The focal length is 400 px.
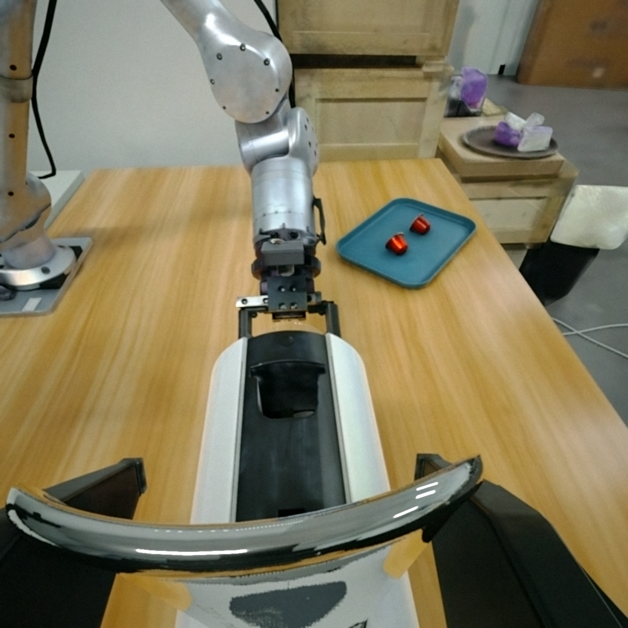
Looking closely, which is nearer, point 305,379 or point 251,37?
point 305,379

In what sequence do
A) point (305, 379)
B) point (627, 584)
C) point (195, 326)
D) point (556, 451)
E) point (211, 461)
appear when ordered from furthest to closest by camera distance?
point (195, 326)
point (556, 451)
point (627, 584)
point (305, 379)
point (211, 461)

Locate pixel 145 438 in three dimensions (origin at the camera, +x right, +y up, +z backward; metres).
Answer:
(-0.179, -0.133, -0.425)

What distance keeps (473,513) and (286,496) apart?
0.448 ft

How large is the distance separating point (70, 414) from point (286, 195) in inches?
13.41

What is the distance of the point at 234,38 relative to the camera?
341 mm

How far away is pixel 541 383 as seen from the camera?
1.570 ft

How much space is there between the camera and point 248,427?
0.199 m

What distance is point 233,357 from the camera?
0.234m

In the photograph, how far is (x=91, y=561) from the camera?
0.090 ft

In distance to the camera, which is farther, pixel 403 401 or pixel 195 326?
pixel 195 326

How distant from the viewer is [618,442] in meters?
0.424

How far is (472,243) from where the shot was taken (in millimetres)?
690

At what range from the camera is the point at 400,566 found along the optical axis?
0.190ft

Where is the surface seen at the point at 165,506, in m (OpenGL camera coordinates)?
(-0.140, -0.181, -0.376)

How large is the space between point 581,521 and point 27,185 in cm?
74.6

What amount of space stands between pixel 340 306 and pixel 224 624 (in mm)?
515

